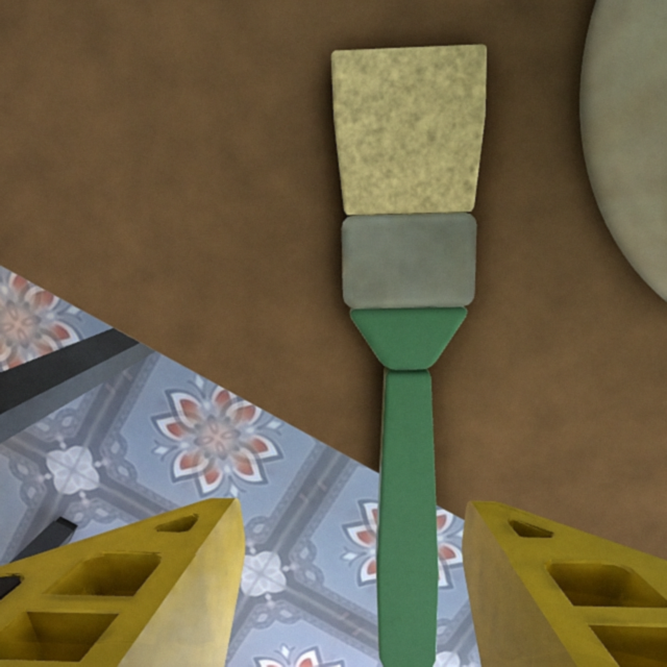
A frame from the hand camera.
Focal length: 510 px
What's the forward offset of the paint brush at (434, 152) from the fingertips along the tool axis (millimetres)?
88 mm

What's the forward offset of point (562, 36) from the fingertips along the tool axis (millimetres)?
107 mm

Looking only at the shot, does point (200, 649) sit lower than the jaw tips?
Yes

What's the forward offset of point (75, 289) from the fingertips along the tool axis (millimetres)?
88 mm

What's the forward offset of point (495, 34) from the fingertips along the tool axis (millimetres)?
107 mm

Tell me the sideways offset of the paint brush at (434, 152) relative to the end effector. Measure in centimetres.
Right: 2 cm

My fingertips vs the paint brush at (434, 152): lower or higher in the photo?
Lower

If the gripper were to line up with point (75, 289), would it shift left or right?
Left

